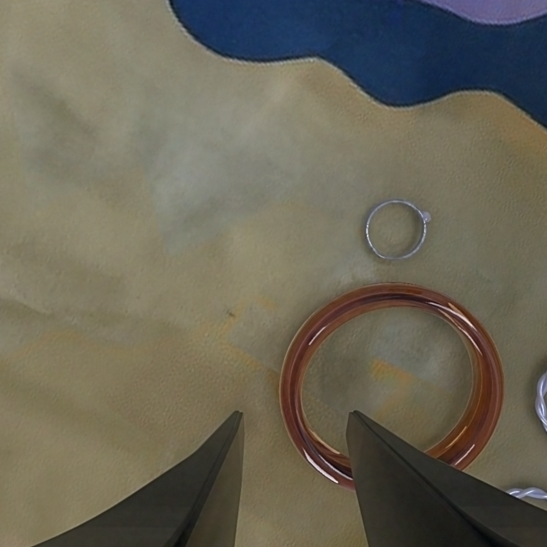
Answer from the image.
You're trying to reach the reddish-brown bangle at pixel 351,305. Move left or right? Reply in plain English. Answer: Relative to the gripper, the reddish-brown bangle at pixel 351,305 is on the right.
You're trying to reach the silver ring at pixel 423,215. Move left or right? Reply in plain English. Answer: Relative to the gripper, the silver ring at pixel 423,215 is on the right.
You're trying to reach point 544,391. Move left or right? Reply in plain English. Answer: Relative to the gripper, point 544,391 is on the right.
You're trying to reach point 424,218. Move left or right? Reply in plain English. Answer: Relative to the gripper, point 424,218 is on the right.
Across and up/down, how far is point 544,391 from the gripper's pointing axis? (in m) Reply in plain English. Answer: In the gripper's frame, pointing the fingers straight at point 544,391 calls for a shift of 0.089 m to the right and 0.012 m down.
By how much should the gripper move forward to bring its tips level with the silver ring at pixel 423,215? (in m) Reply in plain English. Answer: Counting only the direction the gripper points, the silver ring at pixel 423,215 is ahead of the jaw tips by 0.046 m.
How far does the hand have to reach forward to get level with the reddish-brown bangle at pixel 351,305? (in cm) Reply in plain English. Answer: The forward offset of the reddish-brown bangle at pixel 351,305 from the gripper's fingertips along the approach axis is 2.5 cm.
